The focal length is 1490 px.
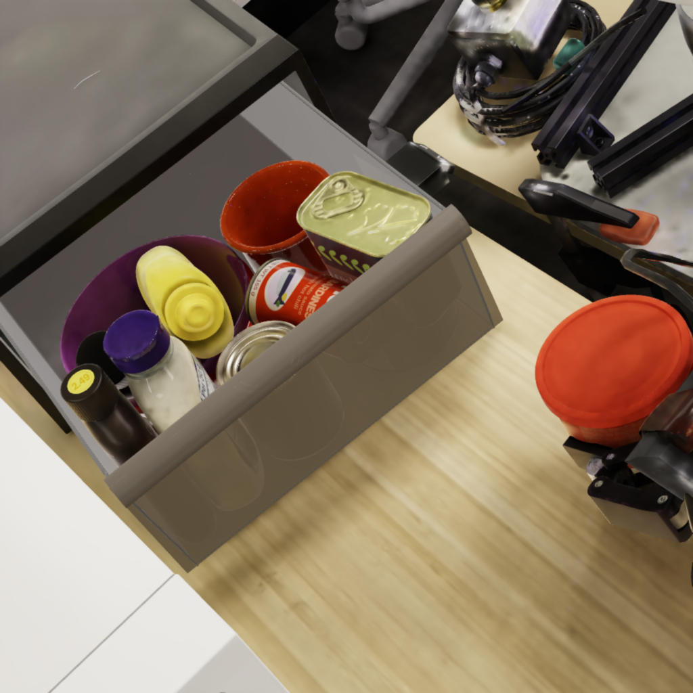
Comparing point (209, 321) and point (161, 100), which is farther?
point (161, 100)

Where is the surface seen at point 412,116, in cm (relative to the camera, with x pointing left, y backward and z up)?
(-11.9, -268.9, 41.4)

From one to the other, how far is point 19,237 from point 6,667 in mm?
651

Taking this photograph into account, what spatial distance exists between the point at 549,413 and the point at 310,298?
0.602ft

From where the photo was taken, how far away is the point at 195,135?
1108mm

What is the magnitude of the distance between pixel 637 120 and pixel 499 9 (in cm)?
15.3

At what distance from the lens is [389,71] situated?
280.3cm

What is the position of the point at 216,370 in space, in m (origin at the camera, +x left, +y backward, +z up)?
(0.091, -1.039, -0.017)

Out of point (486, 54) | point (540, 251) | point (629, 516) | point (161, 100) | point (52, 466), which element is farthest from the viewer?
point (540, 251)

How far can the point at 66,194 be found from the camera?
3.665 feet

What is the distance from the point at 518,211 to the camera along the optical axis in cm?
242.3

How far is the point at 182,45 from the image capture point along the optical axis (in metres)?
1.199

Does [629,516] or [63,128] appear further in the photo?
[63,128]

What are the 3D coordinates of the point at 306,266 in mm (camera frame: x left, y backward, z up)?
(30, -1120, 60)

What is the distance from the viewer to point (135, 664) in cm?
47.4

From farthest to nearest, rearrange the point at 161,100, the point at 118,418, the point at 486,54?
1. the point at 486,54
2. the point at 161,100
3. the point at 118,418

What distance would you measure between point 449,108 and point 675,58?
0.210 meters

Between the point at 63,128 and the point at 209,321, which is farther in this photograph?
the point at 63,128

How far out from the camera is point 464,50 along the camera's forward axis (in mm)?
1307

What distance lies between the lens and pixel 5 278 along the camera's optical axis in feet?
3.558

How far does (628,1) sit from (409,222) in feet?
1.537

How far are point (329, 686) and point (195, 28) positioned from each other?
1.814ft

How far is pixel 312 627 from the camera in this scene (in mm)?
977
